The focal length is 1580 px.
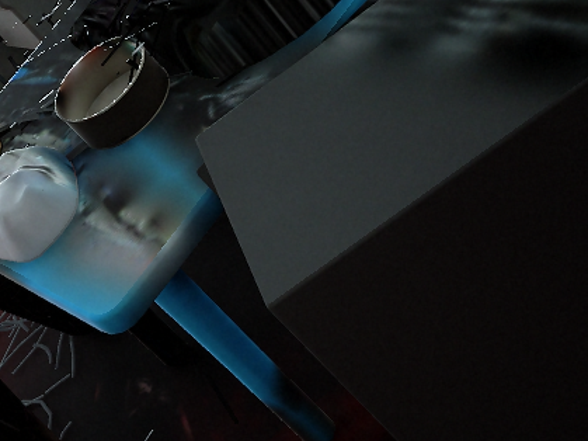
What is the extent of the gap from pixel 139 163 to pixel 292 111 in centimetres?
48.6

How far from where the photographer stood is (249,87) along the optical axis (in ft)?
6.747

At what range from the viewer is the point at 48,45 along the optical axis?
2.425 m

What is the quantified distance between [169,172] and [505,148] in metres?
0.687

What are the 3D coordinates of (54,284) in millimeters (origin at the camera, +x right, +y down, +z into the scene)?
(-311, 83, 2031)

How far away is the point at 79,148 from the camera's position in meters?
2.185

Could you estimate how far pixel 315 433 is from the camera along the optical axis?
2.274 m

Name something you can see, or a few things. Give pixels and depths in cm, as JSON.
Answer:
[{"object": "white lumpy bag", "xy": [37, 212], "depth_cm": 207.5}]

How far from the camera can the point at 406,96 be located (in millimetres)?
1562

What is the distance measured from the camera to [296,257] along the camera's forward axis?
4.938ft

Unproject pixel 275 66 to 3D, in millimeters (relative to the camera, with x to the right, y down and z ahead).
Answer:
(-24, -200, 2052)

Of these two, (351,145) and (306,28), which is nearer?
(351,145)

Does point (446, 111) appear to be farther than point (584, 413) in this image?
No

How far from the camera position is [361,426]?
228.2 centimetres

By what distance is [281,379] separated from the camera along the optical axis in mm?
2209

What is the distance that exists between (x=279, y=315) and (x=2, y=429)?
0.873 meters

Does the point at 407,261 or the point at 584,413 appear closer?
the point at 407,261

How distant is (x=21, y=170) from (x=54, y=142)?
0.129 metres
